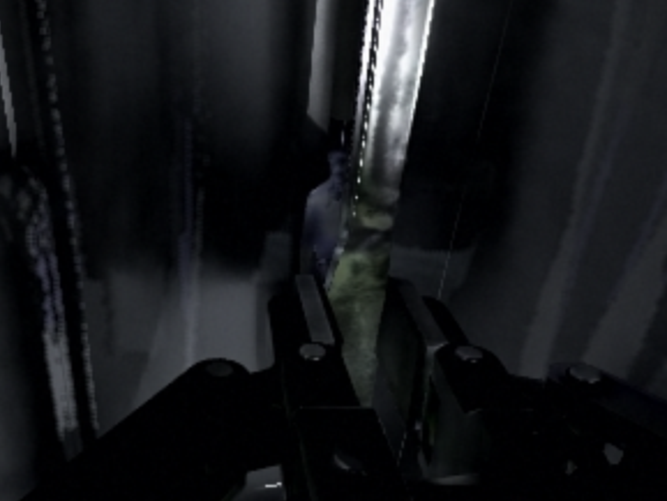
larger camera distance point <121, 446> or point <257, 342> - point <257, 342>
measured distance point <439, 100> to point <257, 342> - 4 inches
camera-to-point <529, 81> distance - 6 inches
camera-nearest of point <439, 100> and point <538, 382> - point <538, 382>
